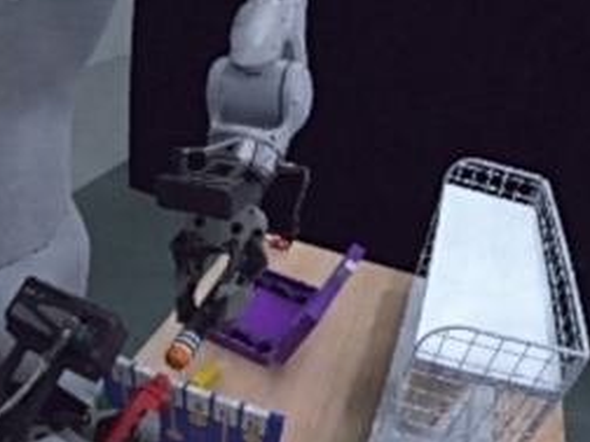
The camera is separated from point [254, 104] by 48.4 cm.
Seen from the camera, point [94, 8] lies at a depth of 33.4 cm.
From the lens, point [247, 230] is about 45.2 cm away.
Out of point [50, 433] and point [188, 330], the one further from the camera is point [188, 330].
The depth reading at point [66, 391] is 88.3 cm.
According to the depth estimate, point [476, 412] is 59.2 cm from the camera.
